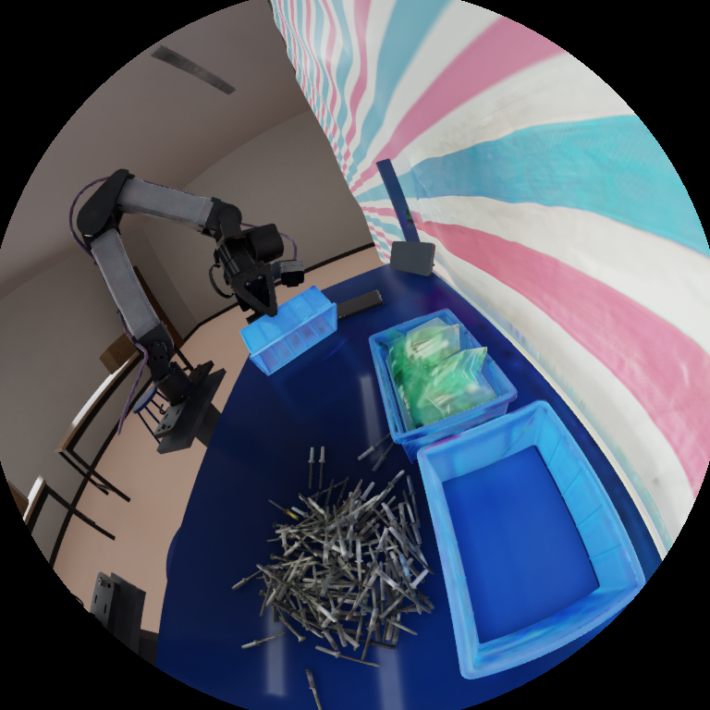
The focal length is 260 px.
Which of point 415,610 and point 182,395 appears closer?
point 415,610

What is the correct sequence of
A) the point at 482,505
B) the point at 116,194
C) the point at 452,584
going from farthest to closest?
1. the point at 116,194
2. the point at 482,505
3. the point at 452,584

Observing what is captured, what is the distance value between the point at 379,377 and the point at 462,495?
122mm

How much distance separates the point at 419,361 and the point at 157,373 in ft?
1.353

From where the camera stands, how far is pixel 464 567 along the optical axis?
4.44 inches

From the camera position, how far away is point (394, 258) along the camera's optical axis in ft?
1.886

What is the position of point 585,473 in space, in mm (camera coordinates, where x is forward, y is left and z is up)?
(89, -128, -66)

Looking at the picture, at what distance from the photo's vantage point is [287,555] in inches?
6.13

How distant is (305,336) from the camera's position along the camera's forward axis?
0.443 metres

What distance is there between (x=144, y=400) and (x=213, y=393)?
71.09 inches

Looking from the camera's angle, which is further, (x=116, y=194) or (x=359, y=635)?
(x=116, y=194)

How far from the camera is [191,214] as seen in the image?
33.1 cm

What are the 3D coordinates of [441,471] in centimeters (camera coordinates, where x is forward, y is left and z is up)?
(16.3, -6.2, -8.3)

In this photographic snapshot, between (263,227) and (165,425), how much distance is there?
0.407 metres

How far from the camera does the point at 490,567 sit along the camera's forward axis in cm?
10.5

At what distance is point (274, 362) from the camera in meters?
0.424

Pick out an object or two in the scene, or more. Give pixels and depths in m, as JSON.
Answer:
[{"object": "empty blue plastic bin", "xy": [485, 532], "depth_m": 0.126}, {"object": "dark grey rectangular block", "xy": [411, 256], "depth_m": 0.516}]

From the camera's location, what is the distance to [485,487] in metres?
0.152
